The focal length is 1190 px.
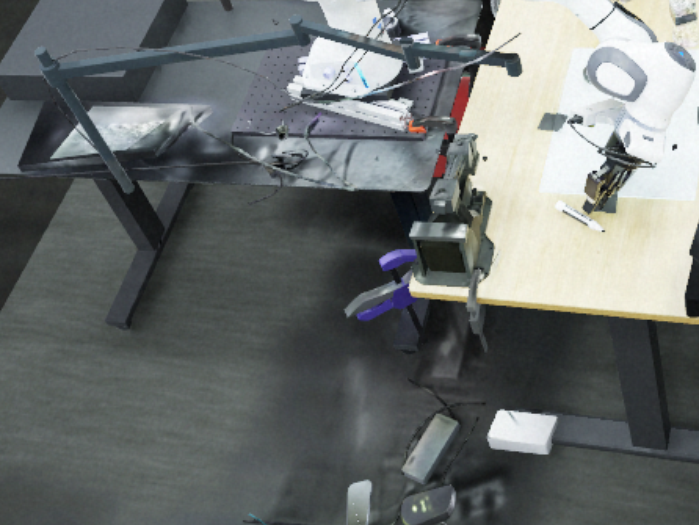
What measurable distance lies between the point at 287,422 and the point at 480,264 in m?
1.00

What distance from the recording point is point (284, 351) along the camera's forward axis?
3.18 meters

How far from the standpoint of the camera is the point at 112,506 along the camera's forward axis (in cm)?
304.7

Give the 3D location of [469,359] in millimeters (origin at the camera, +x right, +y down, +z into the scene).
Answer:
(304, 246, 3007)

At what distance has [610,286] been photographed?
2.12 metres

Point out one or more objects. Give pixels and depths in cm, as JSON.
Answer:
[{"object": "tall speckled block", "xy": [688, 25], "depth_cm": 236.2}]

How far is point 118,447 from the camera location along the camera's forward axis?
3150mm

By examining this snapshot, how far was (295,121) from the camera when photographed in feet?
8.66

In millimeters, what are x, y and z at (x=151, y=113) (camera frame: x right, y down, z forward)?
(-457, -344, 2761)

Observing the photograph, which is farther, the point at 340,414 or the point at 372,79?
the point at 340,414

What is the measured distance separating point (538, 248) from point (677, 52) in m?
0.45

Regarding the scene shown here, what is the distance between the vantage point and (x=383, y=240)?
331.7 centimetres

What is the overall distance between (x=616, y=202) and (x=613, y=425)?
733 millimetres

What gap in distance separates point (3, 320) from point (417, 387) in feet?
4.25

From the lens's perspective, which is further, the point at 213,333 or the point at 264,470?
the point at 213,333

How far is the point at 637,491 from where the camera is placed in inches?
105.38

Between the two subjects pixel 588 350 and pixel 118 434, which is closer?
pixel 588 350

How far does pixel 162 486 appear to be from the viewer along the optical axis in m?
3.04
